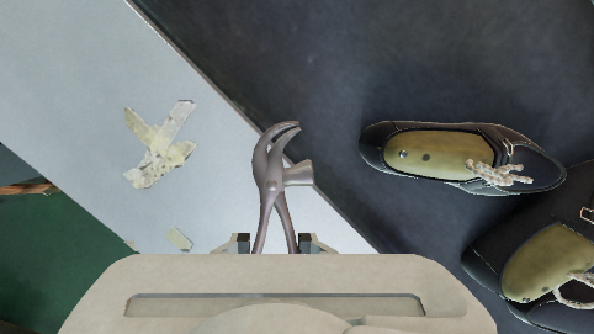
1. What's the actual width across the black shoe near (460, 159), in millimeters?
74 mm
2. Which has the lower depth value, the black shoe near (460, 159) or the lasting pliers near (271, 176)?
The lasting pliers
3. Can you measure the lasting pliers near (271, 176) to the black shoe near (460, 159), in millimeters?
192 mm
